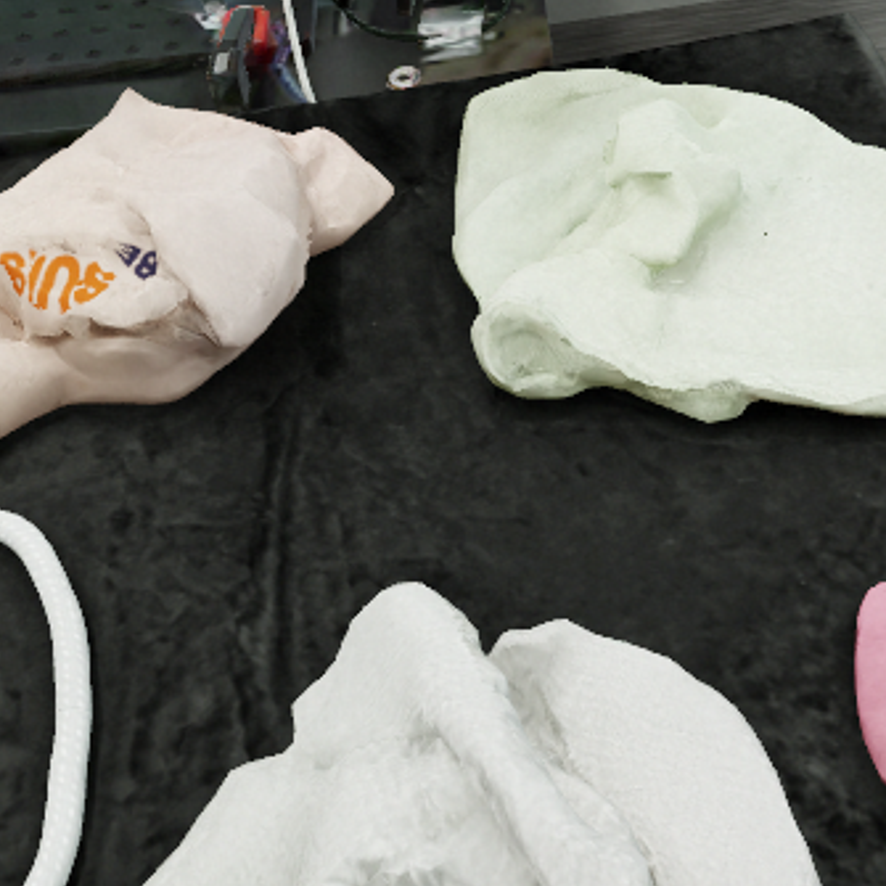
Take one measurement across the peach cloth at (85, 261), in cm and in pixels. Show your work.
Physical span ≈ 12.8 cm
Opposite edges: (31, 173), (171, 401)
Apparent span = √((171 - 31)² + (401 - 173)²) = 268 px
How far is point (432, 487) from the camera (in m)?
0.511
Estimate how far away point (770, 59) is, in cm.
65.2
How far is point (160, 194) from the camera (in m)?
0.492
